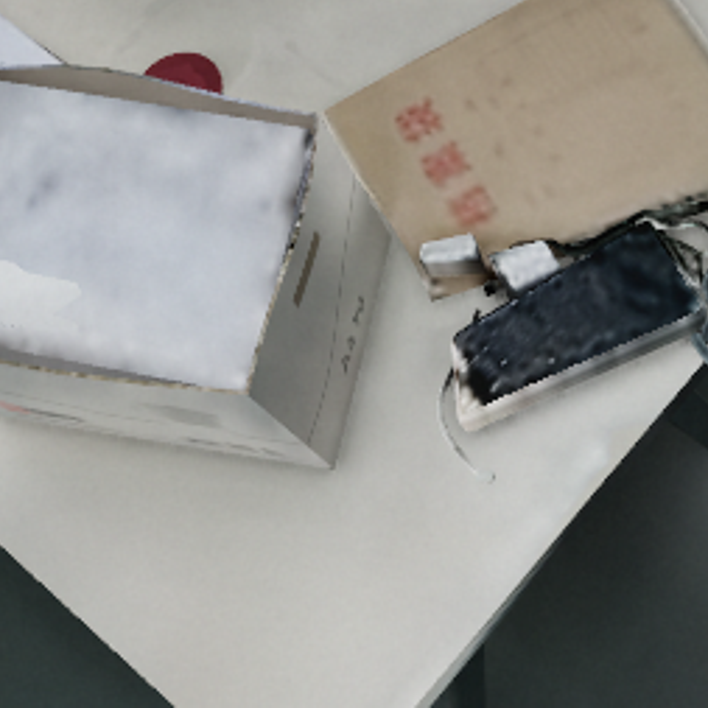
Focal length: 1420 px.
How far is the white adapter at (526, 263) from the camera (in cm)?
127.3
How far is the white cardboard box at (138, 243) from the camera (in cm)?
123.5
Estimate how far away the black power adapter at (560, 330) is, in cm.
122.6
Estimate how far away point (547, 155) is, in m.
1.329
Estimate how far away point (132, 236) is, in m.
1.129
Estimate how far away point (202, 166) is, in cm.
113.0
